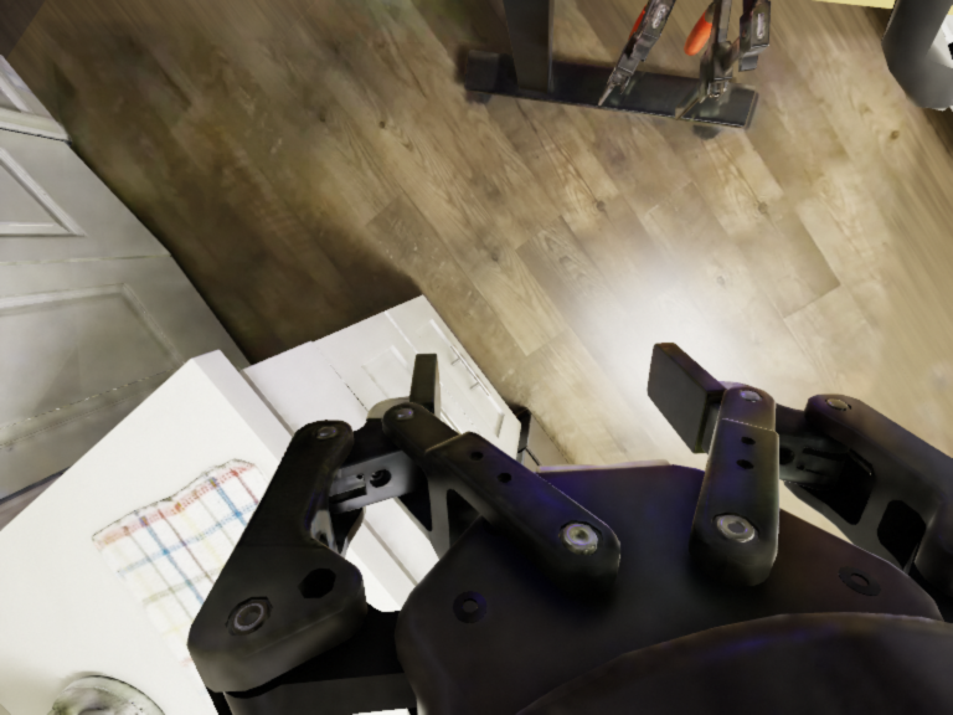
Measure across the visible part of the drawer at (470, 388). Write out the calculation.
Physical size ≈ 45.1 cm
Endpoints: (403, 302), (517, 448)
Apparent size = √((517 - 403)² + (448 - 302)²) = 185 px
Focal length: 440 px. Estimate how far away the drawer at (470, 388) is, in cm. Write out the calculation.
Distance from the camera = focal length · physical size / apparent size = 440 · 45.1 / 185 = 107.3 cm
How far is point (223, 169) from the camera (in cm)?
131.9
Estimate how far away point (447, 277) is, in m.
1.29
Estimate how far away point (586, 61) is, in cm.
110.1
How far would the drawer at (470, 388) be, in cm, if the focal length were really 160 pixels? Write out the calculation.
Distance from the camera = focal length · physical size / apparent size = 160 · 45.1 / 185 = 39.0 cm
